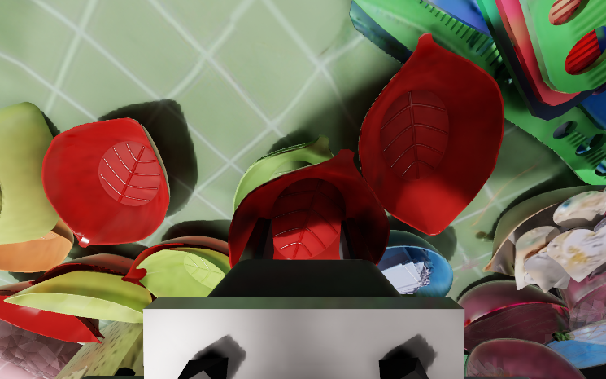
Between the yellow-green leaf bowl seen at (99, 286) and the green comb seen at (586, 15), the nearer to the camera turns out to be the green comb.
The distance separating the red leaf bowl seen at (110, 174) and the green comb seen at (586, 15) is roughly 26.8 cm.
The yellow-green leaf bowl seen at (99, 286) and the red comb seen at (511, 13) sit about 29.5 cm from each other.
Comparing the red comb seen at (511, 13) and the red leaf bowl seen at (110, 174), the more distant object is the red leaf bowl.
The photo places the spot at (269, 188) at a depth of 10.4 cm.
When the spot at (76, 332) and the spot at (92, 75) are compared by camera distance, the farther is the spot at (76, 332).
